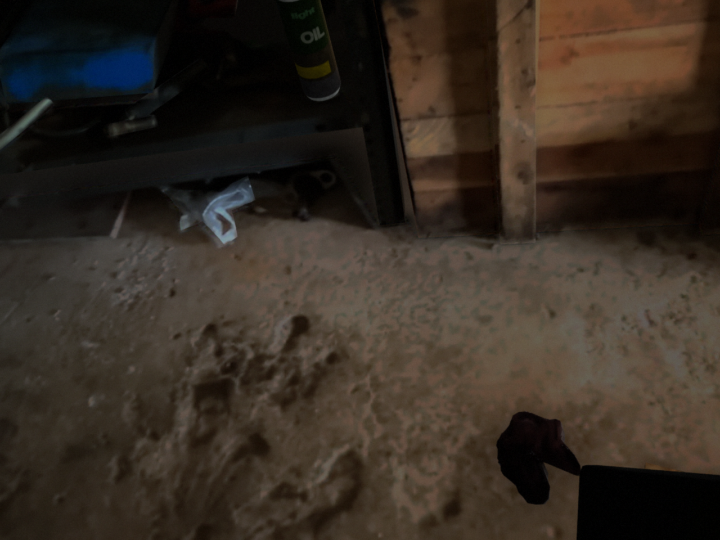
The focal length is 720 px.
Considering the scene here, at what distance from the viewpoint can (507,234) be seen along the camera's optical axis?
96.5 centimetres

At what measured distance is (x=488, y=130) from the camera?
0.853 metres

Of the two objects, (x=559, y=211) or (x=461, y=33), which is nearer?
(x=461, y=33)

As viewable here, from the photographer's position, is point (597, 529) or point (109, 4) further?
point (109, 4)

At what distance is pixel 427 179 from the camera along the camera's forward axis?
926 mm

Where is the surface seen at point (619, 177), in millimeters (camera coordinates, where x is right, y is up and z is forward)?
(319, 114, 892)

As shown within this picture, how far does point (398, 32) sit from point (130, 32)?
37.4 cm

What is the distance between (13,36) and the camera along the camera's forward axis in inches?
38.30

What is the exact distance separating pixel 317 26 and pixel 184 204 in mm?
403

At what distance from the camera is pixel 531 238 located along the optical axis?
0.967 meters

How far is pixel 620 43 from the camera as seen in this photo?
74.5 cm

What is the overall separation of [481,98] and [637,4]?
18.4cm

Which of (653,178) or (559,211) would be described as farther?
(559,211)

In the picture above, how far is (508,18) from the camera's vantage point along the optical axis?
2.341 feet

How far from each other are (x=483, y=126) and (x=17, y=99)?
64.9 centimetres

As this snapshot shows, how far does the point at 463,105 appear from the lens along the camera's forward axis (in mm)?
827

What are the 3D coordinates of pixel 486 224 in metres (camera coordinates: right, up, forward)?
(0.172, 0.062, 0.981)
